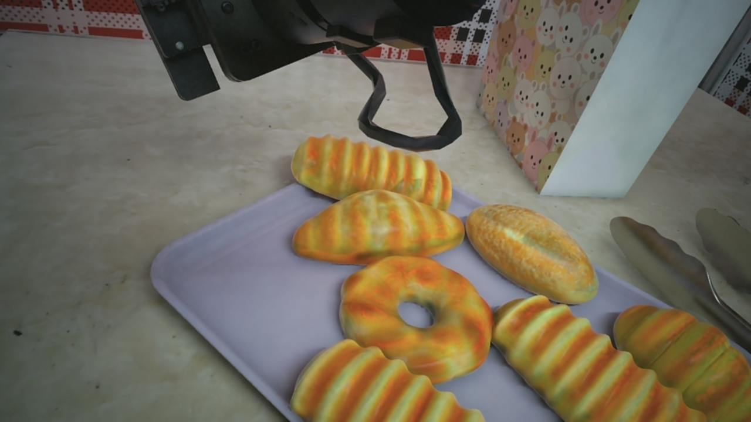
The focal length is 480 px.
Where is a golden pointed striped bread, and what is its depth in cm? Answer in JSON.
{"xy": [357, 221], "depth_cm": 35.8}
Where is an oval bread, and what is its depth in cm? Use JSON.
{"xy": [540, 261], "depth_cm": 35.9}
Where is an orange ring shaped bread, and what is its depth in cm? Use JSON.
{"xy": [401, 283], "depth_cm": 33.7}
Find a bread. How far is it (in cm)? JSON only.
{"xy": [595, 371], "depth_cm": 28.4}
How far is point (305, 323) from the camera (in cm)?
32.0
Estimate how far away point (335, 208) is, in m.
0.37
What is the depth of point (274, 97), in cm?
57.5
